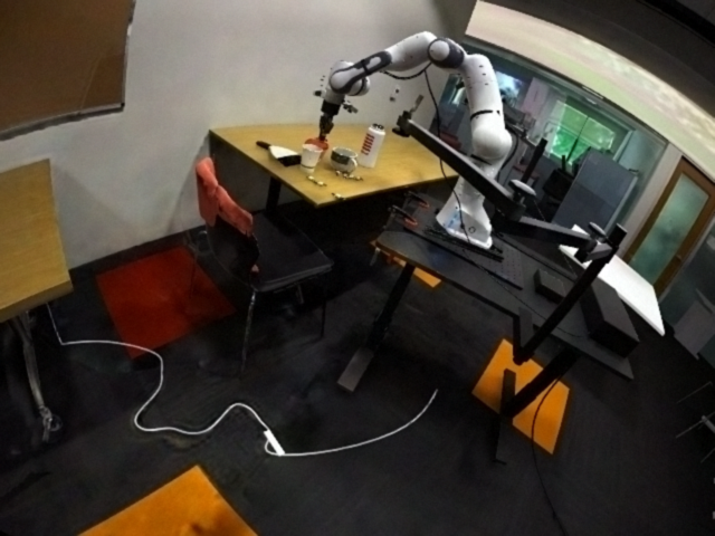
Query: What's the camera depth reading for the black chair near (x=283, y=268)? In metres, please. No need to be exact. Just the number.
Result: 1.2
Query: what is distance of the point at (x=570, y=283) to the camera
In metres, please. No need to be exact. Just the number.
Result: 1.2
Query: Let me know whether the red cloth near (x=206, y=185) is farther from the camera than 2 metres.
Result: no
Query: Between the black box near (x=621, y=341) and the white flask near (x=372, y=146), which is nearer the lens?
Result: black box
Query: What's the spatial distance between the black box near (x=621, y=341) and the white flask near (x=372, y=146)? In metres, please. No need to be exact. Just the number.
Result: 1.4
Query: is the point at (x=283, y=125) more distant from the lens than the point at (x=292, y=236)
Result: yes
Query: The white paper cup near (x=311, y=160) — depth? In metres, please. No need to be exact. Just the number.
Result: 1.3
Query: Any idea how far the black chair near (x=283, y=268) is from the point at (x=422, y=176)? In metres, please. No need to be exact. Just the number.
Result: 1.0
